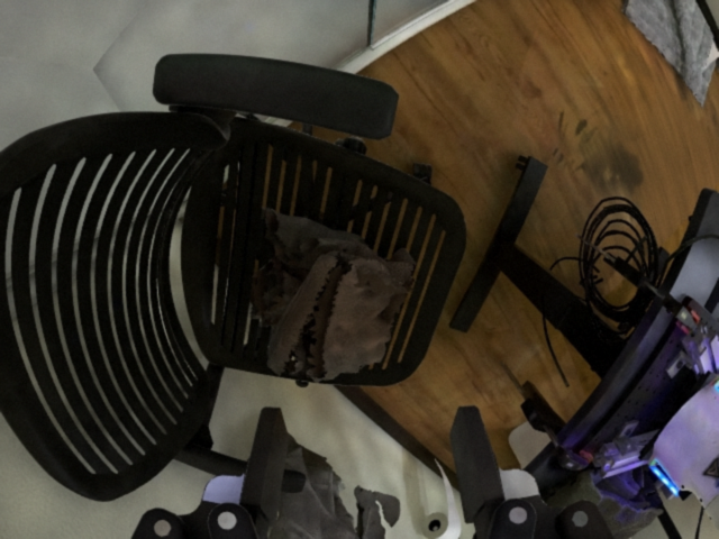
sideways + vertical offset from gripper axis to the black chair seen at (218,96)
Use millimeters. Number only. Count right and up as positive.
(-128, 118)

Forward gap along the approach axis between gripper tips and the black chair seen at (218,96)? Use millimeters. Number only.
214

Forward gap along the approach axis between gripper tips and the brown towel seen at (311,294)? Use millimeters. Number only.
260

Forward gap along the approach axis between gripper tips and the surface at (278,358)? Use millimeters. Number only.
217

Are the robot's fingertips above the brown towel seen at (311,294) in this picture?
no

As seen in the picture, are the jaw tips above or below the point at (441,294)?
below

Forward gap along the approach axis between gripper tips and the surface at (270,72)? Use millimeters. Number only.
213

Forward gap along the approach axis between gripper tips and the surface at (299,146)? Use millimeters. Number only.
433

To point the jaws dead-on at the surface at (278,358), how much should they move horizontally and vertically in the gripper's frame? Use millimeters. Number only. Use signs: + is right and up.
(-105, -182)

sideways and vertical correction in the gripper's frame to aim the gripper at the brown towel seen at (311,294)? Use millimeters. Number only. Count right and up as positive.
(-62, -114)

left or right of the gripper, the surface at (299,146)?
left

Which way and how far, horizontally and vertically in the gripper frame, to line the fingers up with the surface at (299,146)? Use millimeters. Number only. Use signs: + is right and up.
(-96, 41)

